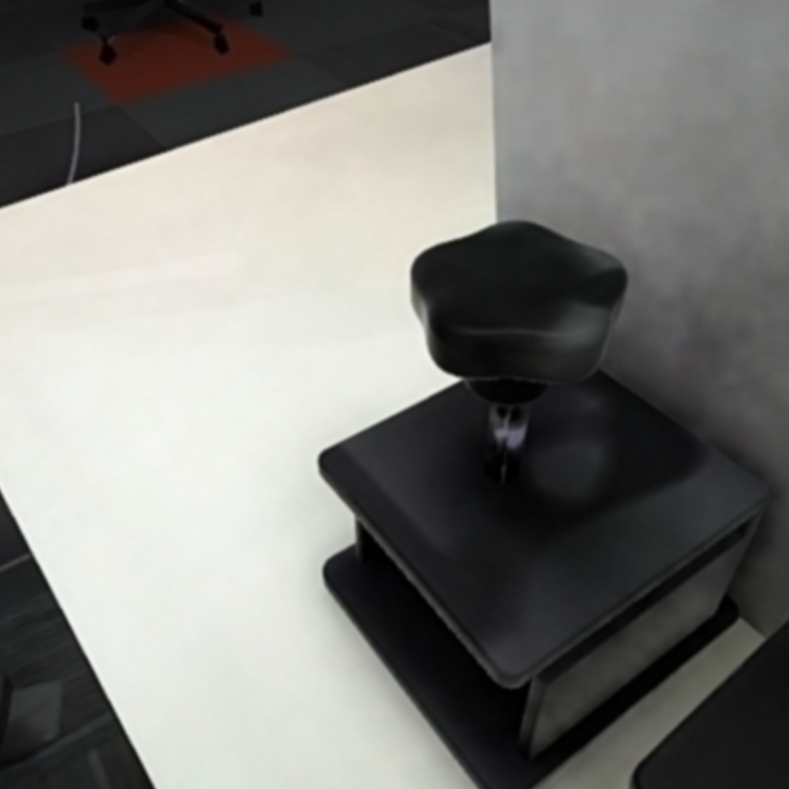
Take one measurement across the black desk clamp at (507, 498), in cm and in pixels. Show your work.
True size ≈ 10.7 cm
Opposite edges: (349, 619), (641, 398)
Size in the image = √((641 − 349)² + (619 − 398)²) = 366 px
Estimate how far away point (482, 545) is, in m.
0.180
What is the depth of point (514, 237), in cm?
16.5
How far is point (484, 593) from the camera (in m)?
0.171
